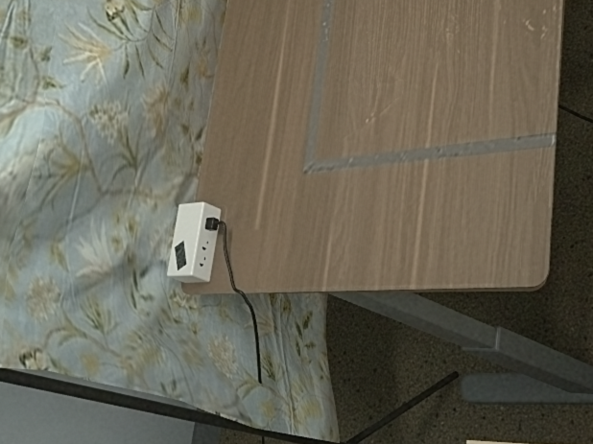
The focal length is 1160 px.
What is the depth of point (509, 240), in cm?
167.6
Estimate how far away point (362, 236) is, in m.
1.876
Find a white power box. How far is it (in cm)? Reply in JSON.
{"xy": [195, 261], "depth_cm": 207.3}
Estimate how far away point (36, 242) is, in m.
1.873
